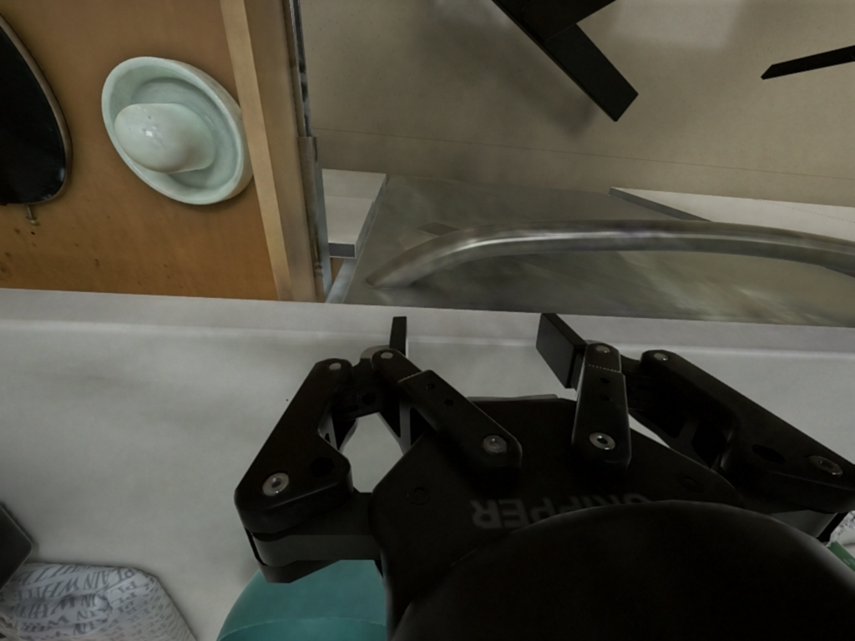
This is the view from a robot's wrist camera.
How far must I push the gripper forward so the fingertips line up with the pale round container at <162, 106>? [inches] A rough figure will do. Answer in a sentence. Answer: Measured along the approach axis, the fingertips are short of the pale round container at <162, 106> by 5 in.
How far must I push the gripper forward so the fingertips line up with the spot at pixel <145, 164>? [inches] A rough figure will do. Answer in a sentence. Answer: Measured along the approach axis, the fingertips are short of the spot at pixel <145, 164> by 4 in.
Is the spot at pixel <682, 350> still farther away than 0.85 in along the line the tool tip is pointing? Yes or no? Answer: No.
Find how much the pale round container at <162, 106> is above or below the end effector axis, per the wrist camera. [inches] A rough figure will do. Answer in a sentence. Answer: The up/down move of the end effector in its own frame that lines it up with the pale round container at <162, 106> is 5 in up.
